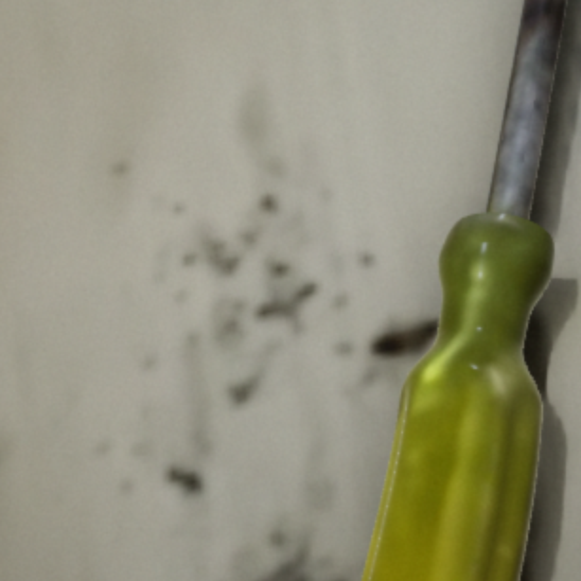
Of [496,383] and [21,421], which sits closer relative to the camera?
[496,383]

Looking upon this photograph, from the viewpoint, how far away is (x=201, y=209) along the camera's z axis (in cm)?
55.0

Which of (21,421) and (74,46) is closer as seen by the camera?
(21,421)

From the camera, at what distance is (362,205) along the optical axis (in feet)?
1.78

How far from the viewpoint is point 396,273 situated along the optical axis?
0.53 m

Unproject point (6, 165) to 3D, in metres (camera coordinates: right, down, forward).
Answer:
(-0.048, -0.021, 0.564)

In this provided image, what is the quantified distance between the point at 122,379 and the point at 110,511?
24 millimetres

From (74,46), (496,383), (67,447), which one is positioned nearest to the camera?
(496,383)

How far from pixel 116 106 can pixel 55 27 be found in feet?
0.07

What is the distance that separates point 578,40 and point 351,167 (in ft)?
0.14

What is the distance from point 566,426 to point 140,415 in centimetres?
7.0

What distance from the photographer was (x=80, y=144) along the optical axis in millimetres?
562

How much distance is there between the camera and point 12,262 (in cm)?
55.3

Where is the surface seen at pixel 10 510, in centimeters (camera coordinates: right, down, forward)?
(-4.5, 3.5, 52.8)

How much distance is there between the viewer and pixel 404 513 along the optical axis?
0.48 m

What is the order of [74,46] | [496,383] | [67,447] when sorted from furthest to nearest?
[74,46] → [67,447] → [496,383]

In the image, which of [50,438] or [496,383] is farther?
[50,438]

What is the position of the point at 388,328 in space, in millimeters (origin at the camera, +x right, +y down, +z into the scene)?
(16, 6, 529)

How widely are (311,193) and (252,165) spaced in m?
0.01

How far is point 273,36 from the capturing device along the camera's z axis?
565 millimetres

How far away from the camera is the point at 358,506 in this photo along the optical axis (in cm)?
51.3

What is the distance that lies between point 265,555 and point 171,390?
0.04 m

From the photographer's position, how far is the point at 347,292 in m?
0.53
